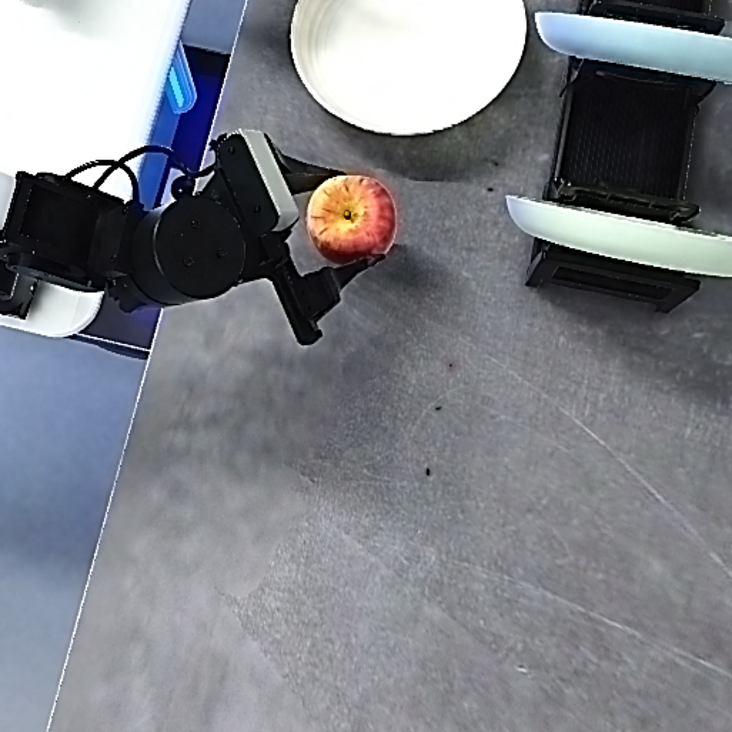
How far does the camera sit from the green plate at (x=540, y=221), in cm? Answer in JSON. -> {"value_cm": 69.0}
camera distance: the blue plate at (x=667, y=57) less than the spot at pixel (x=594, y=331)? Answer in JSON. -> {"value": true}
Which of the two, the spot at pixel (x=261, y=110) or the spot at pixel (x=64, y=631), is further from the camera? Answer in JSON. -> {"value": "spot at pixel (x=64, y=631)"}
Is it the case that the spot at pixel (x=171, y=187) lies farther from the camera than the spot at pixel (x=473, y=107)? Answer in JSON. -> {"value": true}
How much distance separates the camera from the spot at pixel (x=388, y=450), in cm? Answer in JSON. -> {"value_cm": 80.9}
